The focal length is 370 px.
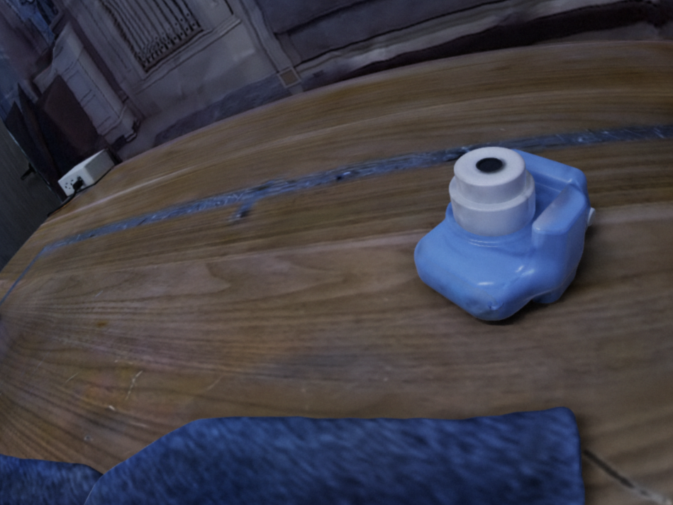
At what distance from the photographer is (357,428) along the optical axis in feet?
0.310

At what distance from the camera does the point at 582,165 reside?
177 mm

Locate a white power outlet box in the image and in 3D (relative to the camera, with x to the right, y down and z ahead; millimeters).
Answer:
(84,179), at (-519, -150, 617)

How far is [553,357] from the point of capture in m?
0.111

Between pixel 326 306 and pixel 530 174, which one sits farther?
pixel 326 306

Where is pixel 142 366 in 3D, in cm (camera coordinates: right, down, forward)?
(-11.0, 6.5, 18.1)

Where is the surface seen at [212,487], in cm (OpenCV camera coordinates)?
(-3.5, 6.7, 8.4)

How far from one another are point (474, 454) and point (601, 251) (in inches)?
4.34

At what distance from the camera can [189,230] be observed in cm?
28.2

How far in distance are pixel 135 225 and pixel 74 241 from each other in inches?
6.16

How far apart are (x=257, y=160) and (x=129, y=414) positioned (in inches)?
10.11

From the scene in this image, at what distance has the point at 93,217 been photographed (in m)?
0.444

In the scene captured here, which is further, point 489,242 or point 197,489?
point 489,242

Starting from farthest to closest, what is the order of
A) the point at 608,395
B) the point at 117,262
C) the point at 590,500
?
the point at 117,262, the point at 608,395, the point at 590,500

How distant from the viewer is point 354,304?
16.5cm

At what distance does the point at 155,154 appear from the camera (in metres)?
0.564

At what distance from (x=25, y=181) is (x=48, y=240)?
146.3 centimetres

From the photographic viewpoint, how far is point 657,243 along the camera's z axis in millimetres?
122
